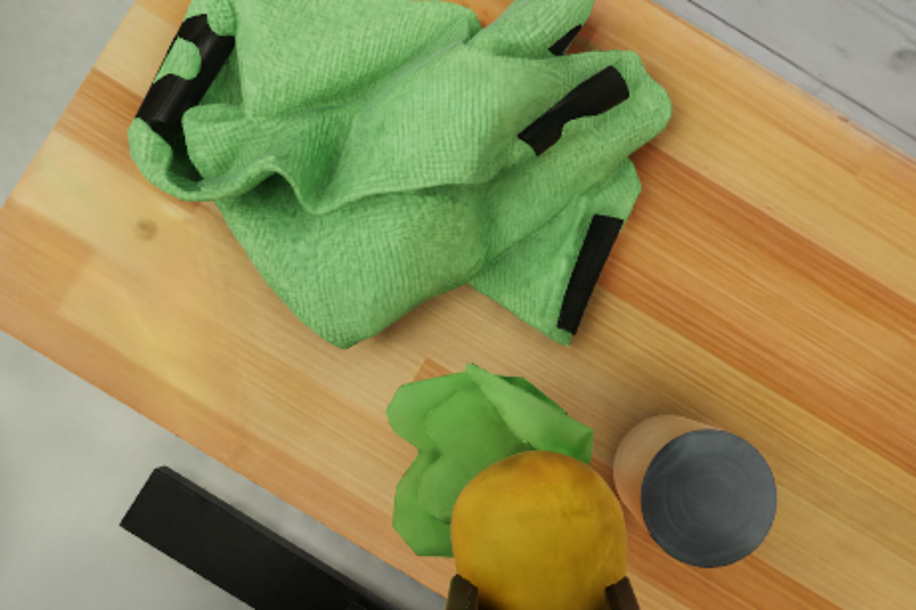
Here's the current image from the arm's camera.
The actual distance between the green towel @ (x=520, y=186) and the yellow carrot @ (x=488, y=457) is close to 122 mm.
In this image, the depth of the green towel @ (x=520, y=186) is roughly 285 mm.
